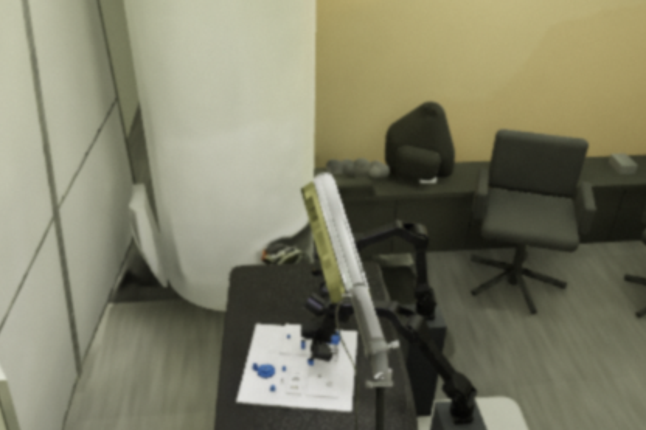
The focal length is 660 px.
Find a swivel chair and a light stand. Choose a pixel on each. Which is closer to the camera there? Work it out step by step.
Swivel chair: pixel (548, 215), depth ≈ 361.4 cm
Light stand: pixel (354, 267), depth ≈ 161.5 cm
Comparison: 161.5 < 361.4
Closer: light stand
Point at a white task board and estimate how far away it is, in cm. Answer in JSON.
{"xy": [334, 388], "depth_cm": 224.0}
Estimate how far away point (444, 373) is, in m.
2.078
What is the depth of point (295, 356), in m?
2.369
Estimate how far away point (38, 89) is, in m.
2.405
